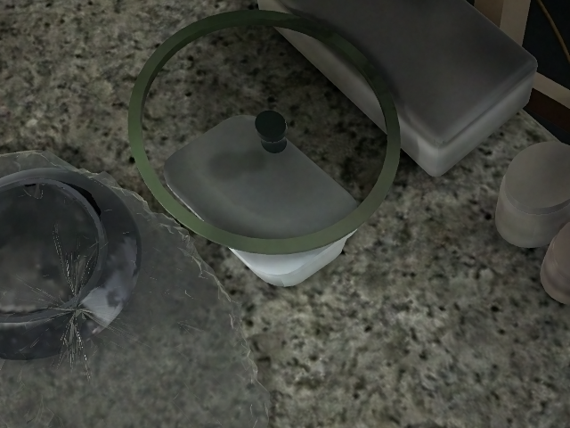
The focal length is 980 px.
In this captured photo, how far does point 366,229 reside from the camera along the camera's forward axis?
2.204 feet

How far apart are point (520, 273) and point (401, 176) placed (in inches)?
4.19

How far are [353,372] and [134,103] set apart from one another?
0.226 meters

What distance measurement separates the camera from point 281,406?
62.4 centimetres

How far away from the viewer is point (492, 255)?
0.654 m

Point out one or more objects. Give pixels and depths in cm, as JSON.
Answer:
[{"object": "glass pot lid", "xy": [240, 134], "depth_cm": 61.8}]

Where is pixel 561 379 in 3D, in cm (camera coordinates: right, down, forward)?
(17.3, 10.3, 61.4)

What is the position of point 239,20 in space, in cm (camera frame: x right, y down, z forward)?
(-3.2, -13.3, 67.5)

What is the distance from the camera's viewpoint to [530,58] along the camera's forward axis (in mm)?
652

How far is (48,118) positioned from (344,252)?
249 millimetres

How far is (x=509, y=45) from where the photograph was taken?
65.8cm

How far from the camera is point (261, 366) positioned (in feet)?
2.089

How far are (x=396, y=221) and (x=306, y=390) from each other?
132mm

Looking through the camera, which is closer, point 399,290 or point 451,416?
point 451,416

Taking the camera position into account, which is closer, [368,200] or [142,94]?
[368,200]

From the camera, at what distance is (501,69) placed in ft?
2.134

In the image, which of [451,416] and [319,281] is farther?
[319,281]

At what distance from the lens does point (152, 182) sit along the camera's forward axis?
619 mm
